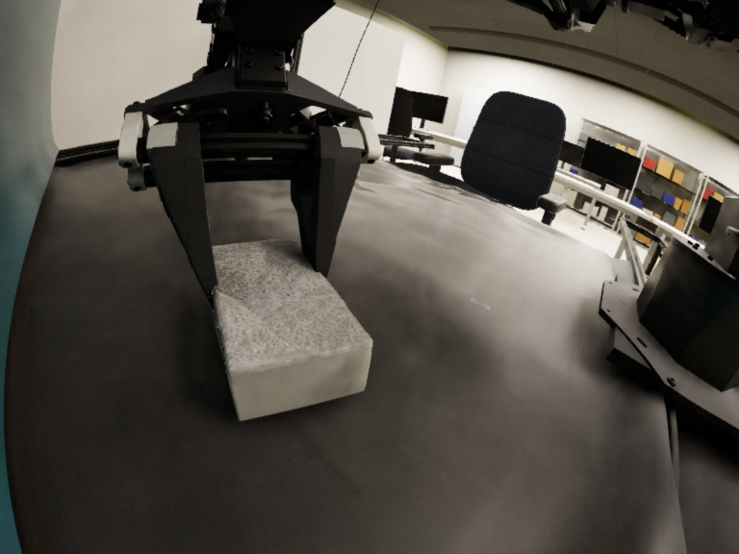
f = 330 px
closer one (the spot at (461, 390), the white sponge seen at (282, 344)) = The white sponge seen at (282, 344).
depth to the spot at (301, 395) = 12.2 cm.
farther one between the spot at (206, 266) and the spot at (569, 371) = The spot at (569, 371).
